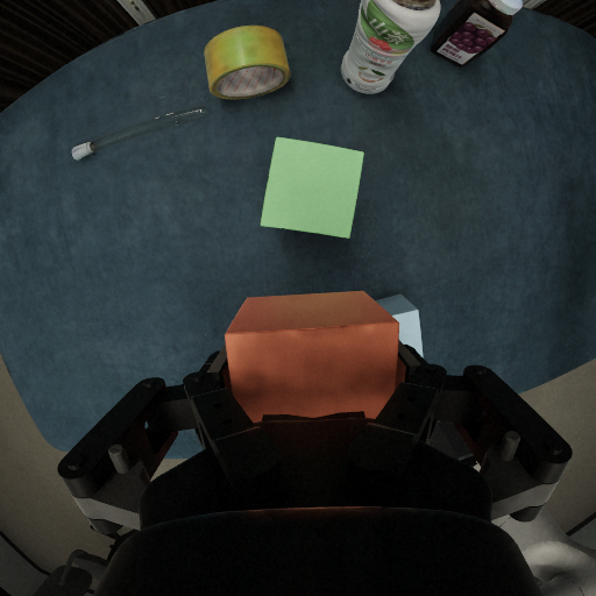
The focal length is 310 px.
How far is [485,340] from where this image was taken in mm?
403

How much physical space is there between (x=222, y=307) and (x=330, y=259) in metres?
0.150

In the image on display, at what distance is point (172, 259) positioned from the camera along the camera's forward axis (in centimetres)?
37.0

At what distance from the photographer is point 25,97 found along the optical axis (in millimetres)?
290

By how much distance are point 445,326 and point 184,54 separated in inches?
20.50

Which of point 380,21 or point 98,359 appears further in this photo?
point 98,359

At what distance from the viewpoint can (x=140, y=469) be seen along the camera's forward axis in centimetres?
6.9

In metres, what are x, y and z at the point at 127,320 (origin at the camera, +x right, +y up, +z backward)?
(-0.245, -0.033, -0.393)

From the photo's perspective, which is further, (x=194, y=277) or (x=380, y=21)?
(x=194, y=277)

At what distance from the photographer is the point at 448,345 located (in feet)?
1.324

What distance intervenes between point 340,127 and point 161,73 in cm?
25.3

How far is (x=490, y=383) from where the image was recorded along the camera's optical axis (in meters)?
0.089

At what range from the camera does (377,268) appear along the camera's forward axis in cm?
37.5

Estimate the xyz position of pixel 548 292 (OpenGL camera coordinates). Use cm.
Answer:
(41.1, 0.9, -38.3)

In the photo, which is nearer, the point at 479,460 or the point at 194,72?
the point at 479,460

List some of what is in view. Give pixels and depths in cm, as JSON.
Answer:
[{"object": "dark juice bottle", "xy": [482, 19], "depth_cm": 18.5}, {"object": "yellow tape roll", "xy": [235, 69], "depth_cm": 23.6}, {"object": "clear glass test tube", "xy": [94, 144], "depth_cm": 30.9}, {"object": "green cube", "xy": [299, 196], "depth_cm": 22.0}, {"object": "white bottle", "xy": [377, 63], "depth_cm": 23.5}]

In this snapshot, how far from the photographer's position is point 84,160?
330mm

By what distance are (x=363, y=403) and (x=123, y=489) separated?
0.099 metres
